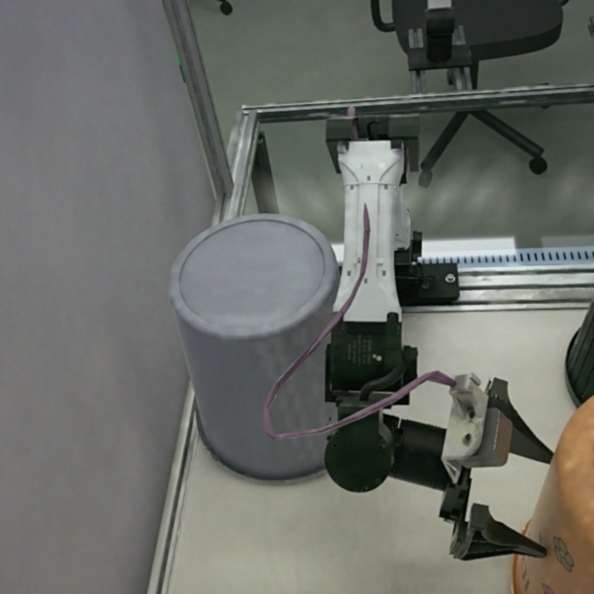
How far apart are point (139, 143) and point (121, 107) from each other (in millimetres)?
68

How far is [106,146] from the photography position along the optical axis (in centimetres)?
84.7

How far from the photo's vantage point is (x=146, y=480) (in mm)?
951

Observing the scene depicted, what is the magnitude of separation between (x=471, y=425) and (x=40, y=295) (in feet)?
1.309

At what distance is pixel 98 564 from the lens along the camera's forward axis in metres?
0.796

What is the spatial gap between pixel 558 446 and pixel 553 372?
39.5 cm

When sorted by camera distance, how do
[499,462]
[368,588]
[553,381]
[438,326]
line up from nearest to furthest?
1. [499,462]
2. [368,588]
3. [553,381]
4. [438,326]

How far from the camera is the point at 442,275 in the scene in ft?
3.764

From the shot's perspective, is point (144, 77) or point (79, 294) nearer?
point (79, 294)

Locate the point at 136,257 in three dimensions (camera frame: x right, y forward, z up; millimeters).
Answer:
(-201, 935, 49)

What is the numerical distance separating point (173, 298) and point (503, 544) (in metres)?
0.424

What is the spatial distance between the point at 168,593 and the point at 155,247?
440 mm

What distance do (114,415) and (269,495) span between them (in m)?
0.240

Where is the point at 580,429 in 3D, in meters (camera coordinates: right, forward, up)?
(0.247, 0.650, -0.116)

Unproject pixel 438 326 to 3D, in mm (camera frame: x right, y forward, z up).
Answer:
(210, 1109, -44)

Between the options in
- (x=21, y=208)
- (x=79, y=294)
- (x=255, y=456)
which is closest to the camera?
(x=21, y=208)

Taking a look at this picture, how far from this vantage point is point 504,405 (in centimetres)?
68.3

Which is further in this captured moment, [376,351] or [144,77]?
[144,77]

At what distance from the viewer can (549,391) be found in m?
1.013

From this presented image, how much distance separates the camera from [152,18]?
3.358 feet

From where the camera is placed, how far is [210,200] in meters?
1.316

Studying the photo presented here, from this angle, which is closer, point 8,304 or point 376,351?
point 8,304

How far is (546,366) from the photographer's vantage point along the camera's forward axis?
103.9 centimetres
